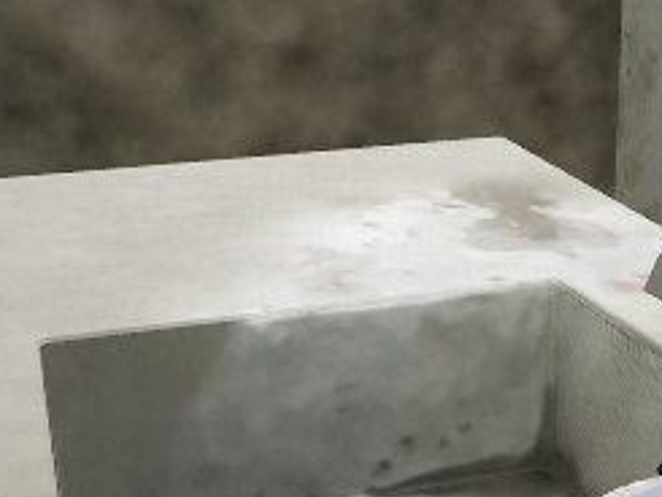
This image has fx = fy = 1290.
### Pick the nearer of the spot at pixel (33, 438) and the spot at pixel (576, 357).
spot at pixel (33, 438)

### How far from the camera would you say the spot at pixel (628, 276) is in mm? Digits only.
983

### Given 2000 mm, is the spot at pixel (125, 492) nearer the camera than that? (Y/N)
Y

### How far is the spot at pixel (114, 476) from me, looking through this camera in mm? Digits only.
941

